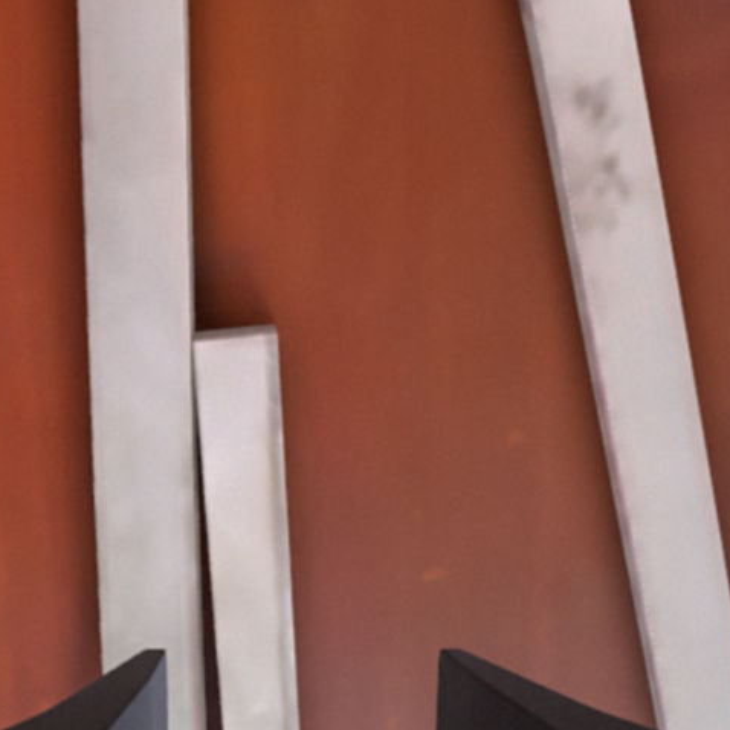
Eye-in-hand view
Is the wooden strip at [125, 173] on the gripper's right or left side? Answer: Going by the photo, left.
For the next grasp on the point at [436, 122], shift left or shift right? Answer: right
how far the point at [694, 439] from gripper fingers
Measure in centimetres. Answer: 8.2 centimetres, roughly.
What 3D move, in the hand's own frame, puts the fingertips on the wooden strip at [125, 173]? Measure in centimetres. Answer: Go 2.6 centimetres to the left, 6.7 centimetres up and 3.5 centimetres forward.
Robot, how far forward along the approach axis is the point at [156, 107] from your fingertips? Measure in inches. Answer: About 1.4 inches, forward only.
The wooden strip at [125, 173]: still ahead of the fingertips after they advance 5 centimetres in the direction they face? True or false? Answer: False.
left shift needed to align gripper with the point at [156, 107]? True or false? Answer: True.
